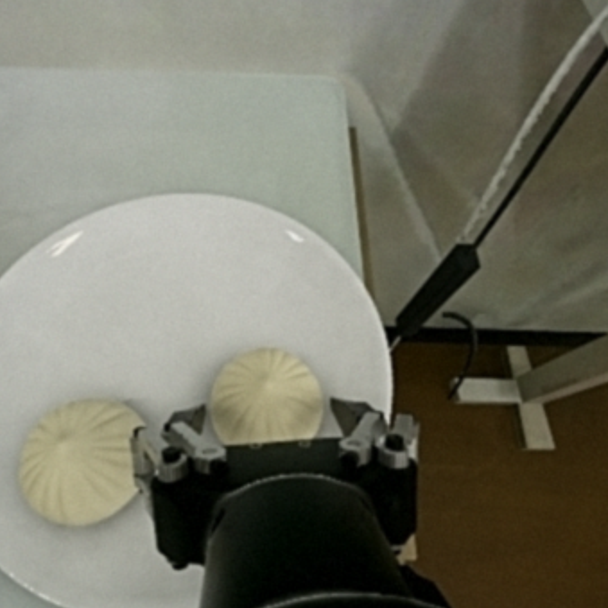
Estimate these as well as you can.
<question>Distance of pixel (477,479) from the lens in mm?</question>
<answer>968</answer>
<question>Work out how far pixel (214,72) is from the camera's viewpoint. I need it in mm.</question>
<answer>456</answer>
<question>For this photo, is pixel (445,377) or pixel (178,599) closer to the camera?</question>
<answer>pixel (178,599)</answer>
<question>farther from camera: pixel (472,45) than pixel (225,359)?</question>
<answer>yes</answer>
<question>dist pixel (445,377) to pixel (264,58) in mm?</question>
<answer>970</answer>
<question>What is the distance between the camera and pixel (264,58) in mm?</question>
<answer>464</answer>
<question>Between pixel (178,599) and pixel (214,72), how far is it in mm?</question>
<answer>529</answer>
